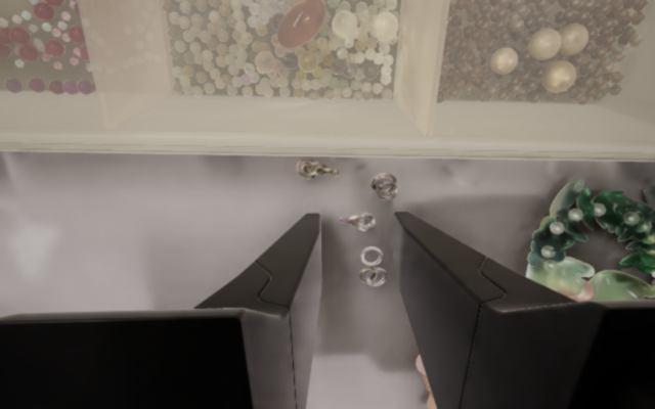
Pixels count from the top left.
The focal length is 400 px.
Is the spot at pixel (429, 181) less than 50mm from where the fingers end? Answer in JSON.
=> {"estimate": true}
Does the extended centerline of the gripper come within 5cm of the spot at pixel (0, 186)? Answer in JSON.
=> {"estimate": false}
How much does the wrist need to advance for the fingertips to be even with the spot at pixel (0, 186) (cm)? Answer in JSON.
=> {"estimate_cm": 0.8}
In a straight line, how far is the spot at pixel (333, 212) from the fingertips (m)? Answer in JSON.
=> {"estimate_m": 0.009}
